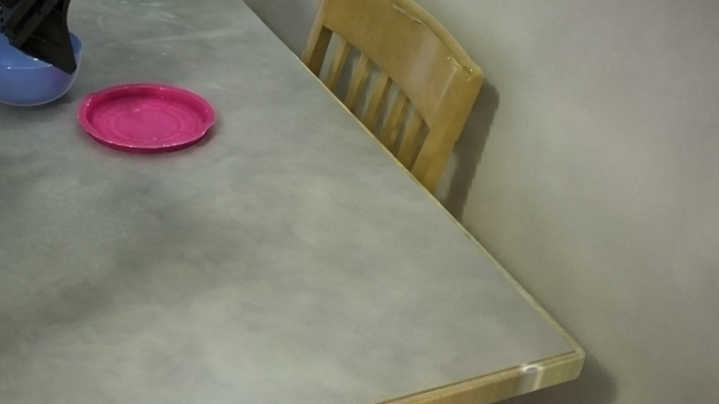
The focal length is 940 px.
How far does the camera sit from the wooden chair @ x=435, y=65?

49 inches

depth from camera for the spot at pixel x=203, y=354

35 inches

What's the distance to the pink lid @ x=139, y=127 from the camera position?

48 inches

